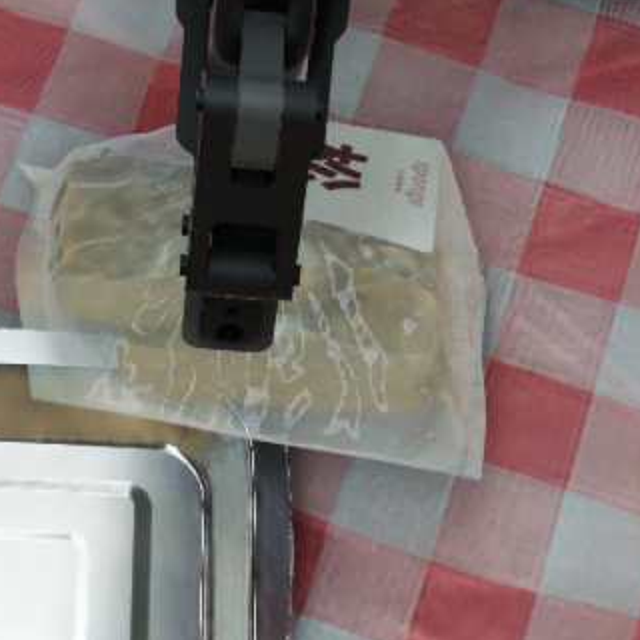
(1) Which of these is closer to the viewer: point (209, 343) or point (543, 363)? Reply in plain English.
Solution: Point (209, 343), by the look of it.
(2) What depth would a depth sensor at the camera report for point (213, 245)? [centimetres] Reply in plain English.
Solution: I'd estimate 67.2 cm.
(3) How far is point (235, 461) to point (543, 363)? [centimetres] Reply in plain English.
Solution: Roughly 9.9 cm.
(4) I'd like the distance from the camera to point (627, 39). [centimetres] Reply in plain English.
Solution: About 92.3 cm from the camera.
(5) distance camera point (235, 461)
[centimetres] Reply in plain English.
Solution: I'd estimate 84.6 cm.
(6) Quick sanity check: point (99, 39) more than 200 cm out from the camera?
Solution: No.
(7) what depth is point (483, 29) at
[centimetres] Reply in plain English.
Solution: Roughly 91.9 cm from the viewpoint.
